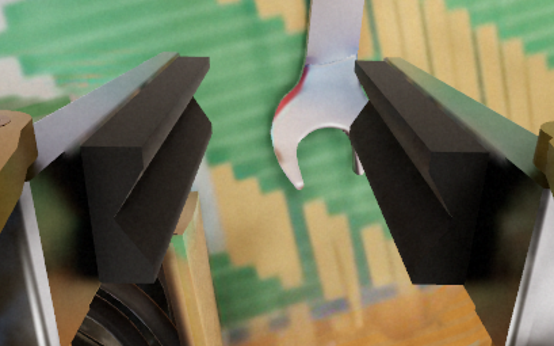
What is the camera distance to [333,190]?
216mm

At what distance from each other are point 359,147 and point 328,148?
0.097 meters

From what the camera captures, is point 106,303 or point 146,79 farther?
point 106,303

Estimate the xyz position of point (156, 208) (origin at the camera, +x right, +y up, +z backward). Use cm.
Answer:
(-1.9, -0.5, -7.8)

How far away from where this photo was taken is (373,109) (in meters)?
0.121

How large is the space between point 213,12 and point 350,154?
0.264 ft

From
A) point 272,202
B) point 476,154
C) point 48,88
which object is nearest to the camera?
point 476,154

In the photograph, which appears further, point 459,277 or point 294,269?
point 294,269

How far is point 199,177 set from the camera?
206 millimetres

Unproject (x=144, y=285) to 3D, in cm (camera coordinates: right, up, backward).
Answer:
(-4.4, -3.7, -16.6)

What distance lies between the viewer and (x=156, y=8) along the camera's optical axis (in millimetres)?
193

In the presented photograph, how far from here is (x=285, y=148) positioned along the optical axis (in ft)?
0.667

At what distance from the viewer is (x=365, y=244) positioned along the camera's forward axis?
0.221 m

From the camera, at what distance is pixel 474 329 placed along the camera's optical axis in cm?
23.5

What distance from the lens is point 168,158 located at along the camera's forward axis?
93 mm

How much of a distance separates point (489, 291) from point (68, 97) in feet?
0.574

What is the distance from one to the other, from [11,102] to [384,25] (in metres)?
0.150
